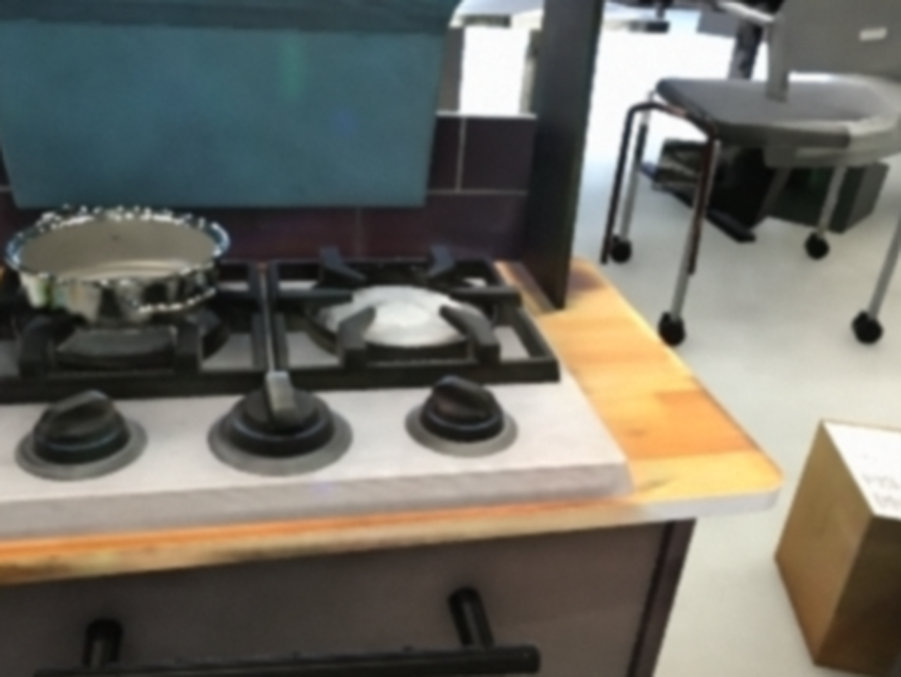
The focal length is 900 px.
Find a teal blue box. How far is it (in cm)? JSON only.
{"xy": [89, 84], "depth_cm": 47.1}
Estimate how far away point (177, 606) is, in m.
0.387
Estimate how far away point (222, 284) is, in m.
0.514
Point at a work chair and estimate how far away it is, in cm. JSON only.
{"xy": [833, 15], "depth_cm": 163.4}
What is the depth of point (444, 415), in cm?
38.7
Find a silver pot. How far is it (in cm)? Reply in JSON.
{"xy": [72, 270], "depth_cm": 45.6}
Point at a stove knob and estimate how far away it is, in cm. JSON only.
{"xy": [84, 418], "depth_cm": 35.8}
